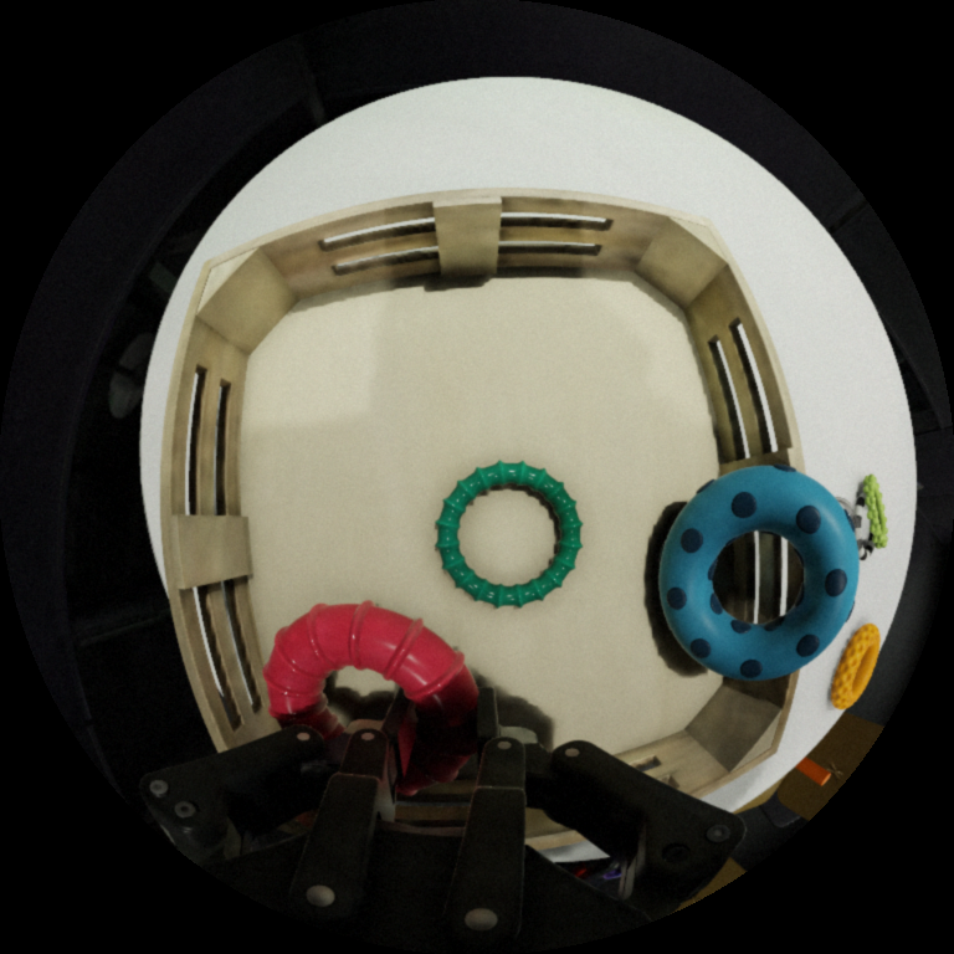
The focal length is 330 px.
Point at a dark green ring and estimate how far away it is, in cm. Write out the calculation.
Position in the image: (526, 595)
Edges: (486, 602), (531, 465)
Size in the image = √((531 - 486)² + (602 - 465)²) = 144 px
Physical size ≈ 6.0 cm
Depth = focal length × physical size / size in the image = 330 × 6.0 / 144 = 13.8 cm
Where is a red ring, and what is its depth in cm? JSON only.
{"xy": [347, 644], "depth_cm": 9.8}
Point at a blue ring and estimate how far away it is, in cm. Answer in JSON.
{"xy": [742, 495], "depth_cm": 9.5}
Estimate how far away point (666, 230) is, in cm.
11.8
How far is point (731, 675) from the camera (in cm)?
9.4
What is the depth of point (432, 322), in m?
0.15
